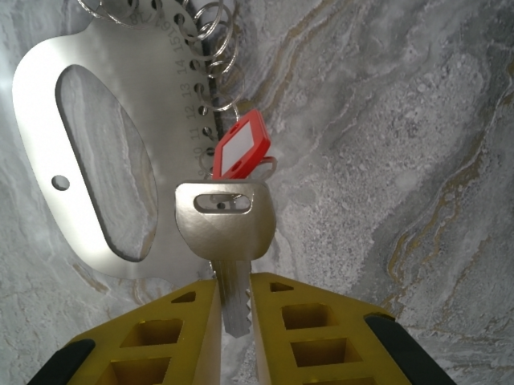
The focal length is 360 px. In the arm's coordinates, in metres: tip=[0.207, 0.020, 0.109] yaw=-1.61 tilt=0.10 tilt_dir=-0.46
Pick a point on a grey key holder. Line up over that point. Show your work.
Grey key holder: pixel (166, 106)
Spot straight below the gripper: (224, 171)
Error right in the picture ≈ -0.022 m
Error up in the picture ≈ 0.034 m
Picture right, in the arm's axes = (cos(yaw), sin(yaw)) = (cos(-1.61), sin(-1.61)) = (-0.039, -0.999)
Picture up, in the arm's axes = (-sin(yaw), cos(yaw)) = (0.999, -0.039)
Move = error right × picture right + error up × picture up = -0.022 × (-0.039, -0.999) + 0.034 × (0.999, -0.039) = (0.035, 0.021) m
New position = tip + move = (0.207, 0.020) + (0.035, 0.021) = (0.242, 0.041) m
Length of the move = √(0.035² + 0.021²) = 0.041 m
Lined up before the move (within 0.02 m)? 0.041 ≥ 0.02, so no
